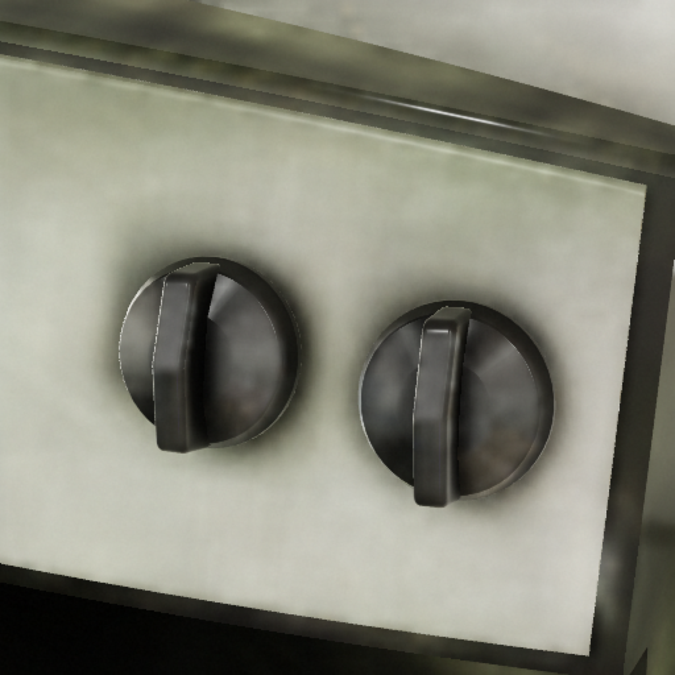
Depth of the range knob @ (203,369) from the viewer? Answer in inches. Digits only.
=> 21.9
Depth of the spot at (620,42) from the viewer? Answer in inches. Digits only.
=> 23.0
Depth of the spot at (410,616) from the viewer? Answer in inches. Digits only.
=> 22.4
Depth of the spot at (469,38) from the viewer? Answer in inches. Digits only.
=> 23.9
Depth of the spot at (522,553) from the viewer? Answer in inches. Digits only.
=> 21.9
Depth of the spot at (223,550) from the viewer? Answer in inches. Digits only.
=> 23.0
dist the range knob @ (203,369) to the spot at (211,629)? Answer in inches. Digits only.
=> 5.0
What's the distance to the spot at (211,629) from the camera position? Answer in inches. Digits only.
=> 25.8
